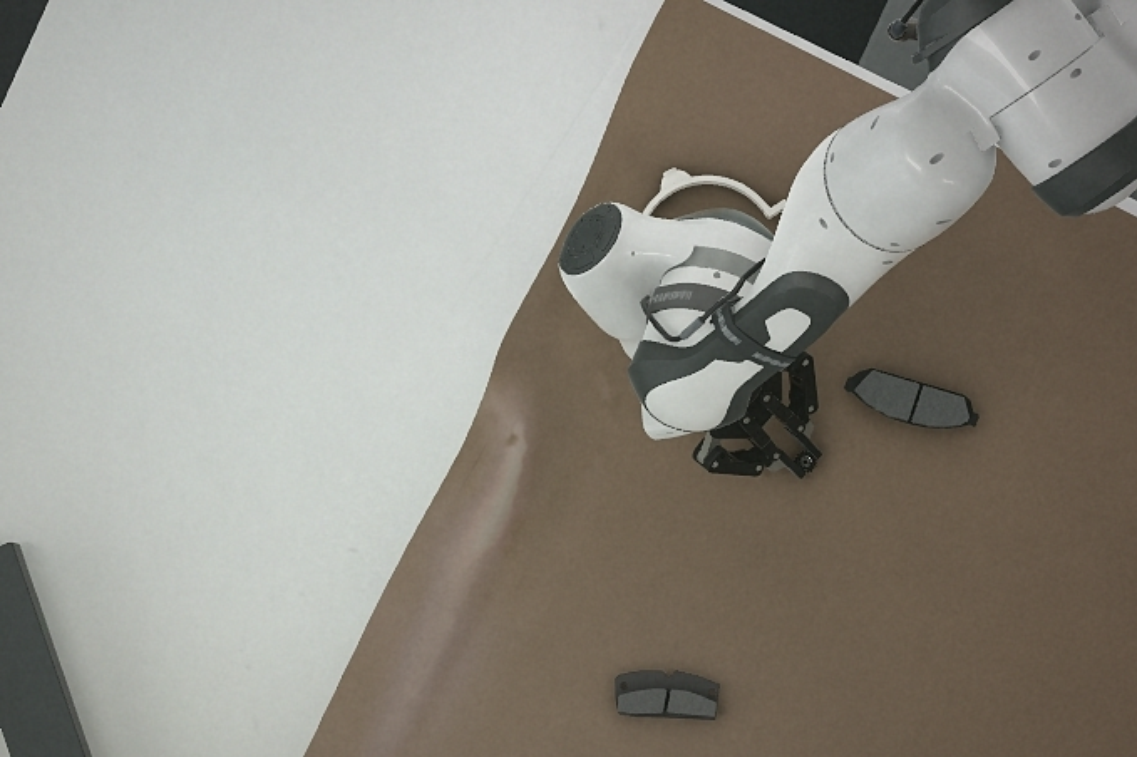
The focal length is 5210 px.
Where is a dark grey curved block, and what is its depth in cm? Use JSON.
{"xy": [692, 704], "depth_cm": 445.2}
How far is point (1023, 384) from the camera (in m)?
4.488
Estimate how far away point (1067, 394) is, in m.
4.487
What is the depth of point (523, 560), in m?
4.478
